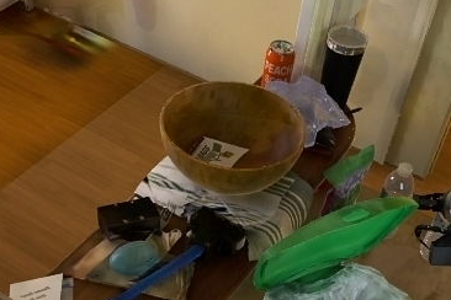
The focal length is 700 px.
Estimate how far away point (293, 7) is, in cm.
287.1
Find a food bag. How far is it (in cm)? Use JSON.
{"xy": [351, 177], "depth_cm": 143.9}
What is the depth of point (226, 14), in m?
3.086
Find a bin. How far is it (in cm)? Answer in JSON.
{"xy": [348, 232], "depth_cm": 111.5}
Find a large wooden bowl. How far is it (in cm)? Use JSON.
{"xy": [253, 150], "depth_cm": 144.7}
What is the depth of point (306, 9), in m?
1.504
